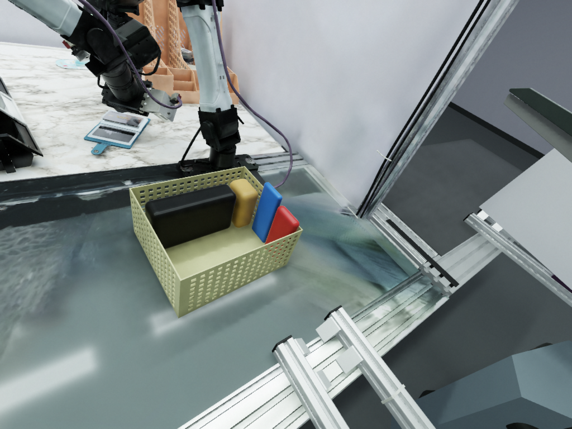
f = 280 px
Prompt: From where the camera is, is the light grey card at (116,114) the more distant one compared to pixel (46,388)?
[A] No
[B] Yes
Response: [B] Yes

Prompt: Pick the farther one: pixel (139,248) or the blue card holder at (97,139).
[A] the blue card holder at (97,139)
[B] pixel (139,248)
Response: [A] the blue card holder at (97,139)

Prompt: Estimate the camera's range to the black block at (218,206).
[A] 32.6 cm
[B] 52.6 cm
Response: [B] 52.6 cm

Prompt: From the camera, how far is the pale yellow basket at (196,282)?
[A] 18.3 cm
[B] 40.1 cm
Response: [B] 40.1 cm

Prompt: Can you tell how far pixel (105,296) is from the camera?
[A] 43.6 cm
[B] 66.1 cm
Response: [A] 43.6 cm

Prompt: Along the viewing direction, how far away is pixel (90,271)?
[A] 68.3 cm
[B] 45.7 cm
[C] 101.9 cm
Response: [B] 45.7 cm

